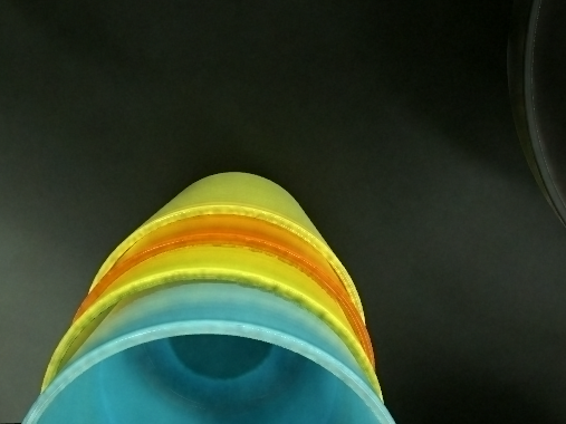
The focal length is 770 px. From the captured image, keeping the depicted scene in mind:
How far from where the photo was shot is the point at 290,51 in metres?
0.272

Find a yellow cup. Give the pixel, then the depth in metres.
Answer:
[210,200], 0.208 metres

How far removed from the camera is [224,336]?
0.224 meters

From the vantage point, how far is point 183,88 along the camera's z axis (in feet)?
0.902

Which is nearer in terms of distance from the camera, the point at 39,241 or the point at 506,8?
the point at 506,8

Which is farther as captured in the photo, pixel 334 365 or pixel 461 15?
pixel 461 15

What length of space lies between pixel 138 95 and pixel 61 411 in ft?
0.461

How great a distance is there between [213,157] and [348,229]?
0.057 meters

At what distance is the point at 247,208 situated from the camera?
0.199 meters

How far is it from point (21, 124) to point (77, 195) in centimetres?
3.3

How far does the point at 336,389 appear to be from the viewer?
19.6 centimetres

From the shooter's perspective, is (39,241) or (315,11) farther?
(39,241)

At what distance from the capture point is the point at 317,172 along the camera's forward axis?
0.284 m

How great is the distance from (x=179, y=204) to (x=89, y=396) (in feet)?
0.189

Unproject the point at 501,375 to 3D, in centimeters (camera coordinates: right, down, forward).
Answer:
(8.6, 6.4, 30.8)

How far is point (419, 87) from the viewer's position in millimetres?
276

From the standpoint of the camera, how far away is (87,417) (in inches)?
7.21

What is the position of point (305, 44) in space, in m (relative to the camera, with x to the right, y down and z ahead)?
(0.008, -0.059, 0.272)
